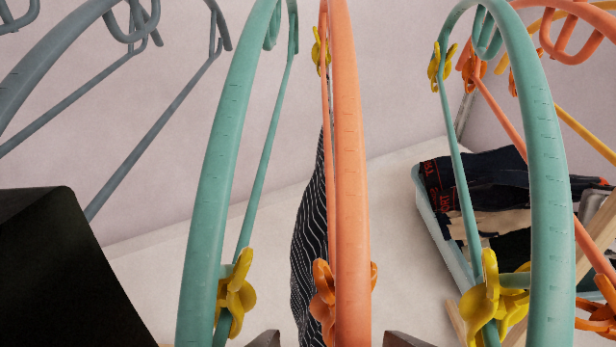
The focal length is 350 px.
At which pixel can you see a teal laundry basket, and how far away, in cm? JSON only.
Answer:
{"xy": [445, 249], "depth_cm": 65.1}

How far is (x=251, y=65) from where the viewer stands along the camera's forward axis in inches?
5.27

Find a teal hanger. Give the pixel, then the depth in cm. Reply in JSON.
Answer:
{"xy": [545, 295], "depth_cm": 9.0}

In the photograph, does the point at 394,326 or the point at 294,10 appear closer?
the point at 294,10

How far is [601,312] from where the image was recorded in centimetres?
12.6

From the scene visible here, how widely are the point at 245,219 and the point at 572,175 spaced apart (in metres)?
0.558

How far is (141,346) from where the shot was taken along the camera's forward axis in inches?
0.95

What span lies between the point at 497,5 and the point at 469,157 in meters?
0.563

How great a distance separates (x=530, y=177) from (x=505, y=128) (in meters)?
0.174

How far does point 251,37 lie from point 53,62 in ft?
0.260

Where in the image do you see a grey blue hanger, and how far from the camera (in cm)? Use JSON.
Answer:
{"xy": [12, 90], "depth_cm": 12.3}

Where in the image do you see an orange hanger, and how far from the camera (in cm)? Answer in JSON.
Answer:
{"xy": [351, 283], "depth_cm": 9.7}

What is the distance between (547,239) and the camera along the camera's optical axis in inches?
3.70

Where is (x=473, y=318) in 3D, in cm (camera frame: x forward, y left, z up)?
(13.0, -6.1, -5.4)

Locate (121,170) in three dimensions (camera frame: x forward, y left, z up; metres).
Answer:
(0.198, 0.106, 0.002)

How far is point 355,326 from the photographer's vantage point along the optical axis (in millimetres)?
95

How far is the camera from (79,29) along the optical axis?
0.152m

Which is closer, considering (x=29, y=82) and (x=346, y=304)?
(x=346, y=304)

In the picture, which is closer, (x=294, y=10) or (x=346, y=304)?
(x=346, y=304)

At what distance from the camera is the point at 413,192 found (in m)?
0.835

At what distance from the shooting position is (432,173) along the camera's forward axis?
70.0 centimetres
